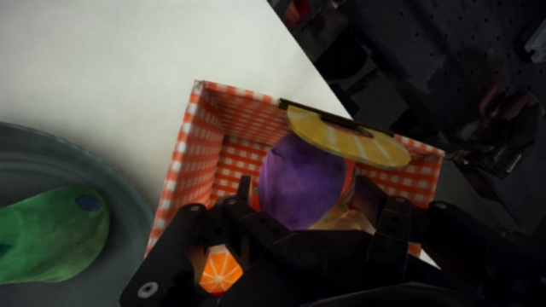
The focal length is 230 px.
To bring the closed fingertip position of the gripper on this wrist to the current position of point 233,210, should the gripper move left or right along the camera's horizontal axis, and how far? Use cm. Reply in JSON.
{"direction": "left", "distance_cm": 4.1}

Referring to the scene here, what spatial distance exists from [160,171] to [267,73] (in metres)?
0.139

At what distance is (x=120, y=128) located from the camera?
0.203 m

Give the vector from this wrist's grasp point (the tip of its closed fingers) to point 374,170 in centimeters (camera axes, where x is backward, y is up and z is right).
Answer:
(-3.3, 0.6, 7.1)

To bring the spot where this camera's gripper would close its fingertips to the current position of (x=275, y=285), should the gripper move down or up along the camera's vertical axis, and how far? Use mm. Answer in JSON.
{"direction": "down", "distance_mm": 19}

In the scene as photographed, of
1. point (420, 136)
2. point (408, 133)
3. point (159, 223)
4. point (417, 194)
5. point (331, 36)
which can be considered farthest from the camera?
point (408, 133)

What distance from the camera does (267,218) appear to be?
98 mm

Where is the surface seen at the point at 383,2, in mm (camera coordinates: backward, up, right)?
(-213, 139, 102)

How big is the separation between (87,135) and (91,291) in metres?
0.137

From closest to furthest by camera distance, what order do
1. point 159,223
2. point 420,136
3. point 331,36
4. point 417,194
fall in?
point 159,223
point 417,194
point 331,36
point 420,136

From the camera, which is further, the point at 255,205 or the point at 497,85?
the point at 497,85

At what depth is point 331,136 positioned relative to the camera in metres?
0.117

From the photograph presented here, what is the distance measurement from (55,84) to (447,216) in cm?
28.6

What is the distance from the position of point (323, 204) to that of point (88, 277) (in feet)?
0.710

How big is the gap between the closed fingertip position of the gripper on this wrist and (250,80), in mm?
116

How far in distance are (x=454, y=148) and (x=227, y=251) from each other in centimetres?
25.5

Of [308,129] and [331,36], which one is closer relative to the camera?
[308,129]

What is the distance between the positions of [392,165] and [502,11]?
27.9 centimetres

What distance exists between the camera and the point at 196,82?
0.121m

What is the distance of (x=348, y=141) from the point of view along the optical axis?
119mm

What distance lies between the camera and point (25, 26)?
18.0 centimetres

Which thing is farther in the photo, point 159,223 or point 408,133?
point 408,133

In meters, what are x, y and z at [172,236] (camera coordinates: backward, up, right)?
(-0.093, -0.034, -0.041)

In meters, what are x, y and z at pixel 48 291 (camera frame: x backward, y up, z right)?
(-0.194, -0.116, -0.190)

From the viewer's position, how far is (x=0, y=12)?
17.6cm

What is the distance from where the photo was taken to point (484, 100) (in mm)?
254

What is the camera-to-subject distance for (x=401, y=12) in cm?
21.9
